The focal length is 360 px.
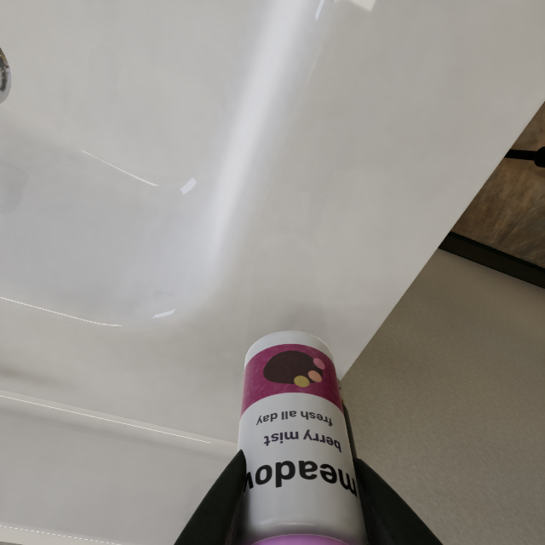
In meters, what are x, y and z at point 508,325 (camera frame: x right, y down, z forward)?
(0.475, 0.107, 0.724)

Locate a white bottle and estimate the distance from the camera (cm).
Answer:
(289, 432), 11.1 cm

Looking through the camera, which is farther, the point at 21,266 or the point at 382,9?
the point at 21,266

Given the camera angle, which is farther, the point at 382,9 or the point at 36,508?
the point at 36,508

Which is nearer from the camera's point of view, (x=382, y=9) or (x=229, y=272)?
(x=382, y=9)

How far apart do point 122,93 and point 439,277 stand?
73.5 centimetres

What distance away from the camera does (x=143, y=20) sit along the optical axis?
235 millimetres

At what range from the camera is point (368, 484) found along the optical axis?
109mm

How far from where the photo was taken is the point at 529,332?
2.412ft

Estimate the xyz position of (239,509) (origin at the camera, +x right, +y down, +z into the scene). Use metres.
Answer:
(-0.009, 0.066, 0.100)

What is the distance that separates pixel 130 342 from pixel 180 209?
0.116 metres

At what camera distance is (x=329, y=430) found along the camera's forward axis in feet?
0.378

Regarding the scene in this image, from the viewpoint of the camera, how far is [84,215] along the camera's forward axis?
0.849 ft

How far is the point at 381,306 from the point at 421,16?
130 millimetres

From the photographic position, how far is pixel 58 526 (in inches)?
7.66

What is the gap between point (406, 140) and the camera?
148mm

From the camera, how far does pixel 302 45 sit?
0.437 ft

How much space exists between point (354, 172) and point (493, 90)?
0.059 m
